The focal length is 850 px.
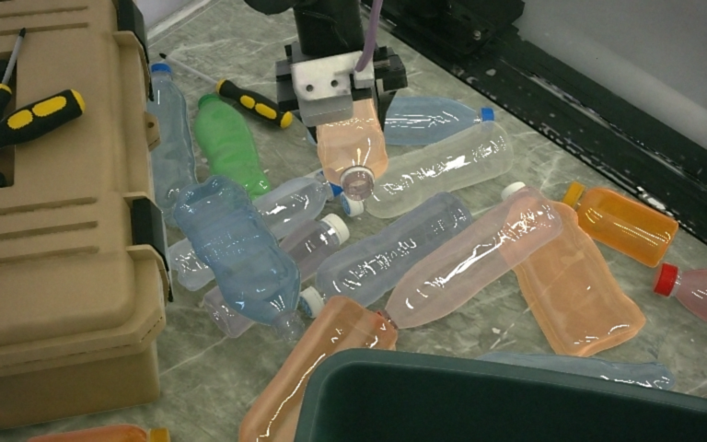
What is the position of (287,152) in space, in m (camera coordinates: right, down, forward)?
(-0.080, -0.083, 1.029)

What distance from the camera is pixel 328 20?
69.1 cm

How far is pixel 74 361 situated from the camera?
69.7 cm

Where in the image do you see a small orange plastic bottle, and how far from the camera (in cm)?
(649,226), 91.5 cm

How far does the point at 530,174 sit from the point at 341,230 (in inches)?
10.15

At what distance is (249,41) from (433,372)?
2.414 ft

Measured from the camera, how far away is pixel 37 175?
729 mm

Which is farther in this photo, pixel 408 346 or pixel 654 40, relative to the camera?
pixel 654 40

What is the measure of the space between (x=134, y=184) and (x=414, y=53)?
1.638 ft

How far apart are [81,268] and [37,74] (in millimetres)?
221

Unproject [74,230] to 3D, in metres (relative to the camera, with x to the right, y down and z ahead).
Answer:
(-0.231, 0.008, 0.700)

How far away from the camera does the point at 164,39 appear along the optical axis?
1.132 m

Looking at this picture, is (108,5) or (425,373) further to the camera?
(108,5)

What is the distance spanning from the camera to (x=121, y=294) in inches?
26.55

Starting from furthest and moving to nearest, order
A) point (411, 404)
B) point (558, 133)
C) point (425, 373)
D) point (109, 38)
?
1. point (558, 133)
2. point (109, 38)
3. point (411, 404)
4. point (425, 373)

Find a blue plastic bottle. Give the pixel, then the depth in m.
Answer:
(233, 229), 0.865 m

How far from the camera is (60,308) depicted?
66.4 cm

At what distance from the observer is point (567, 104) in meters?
1.082

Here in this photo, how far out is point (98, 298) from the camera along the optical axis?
67.1cm
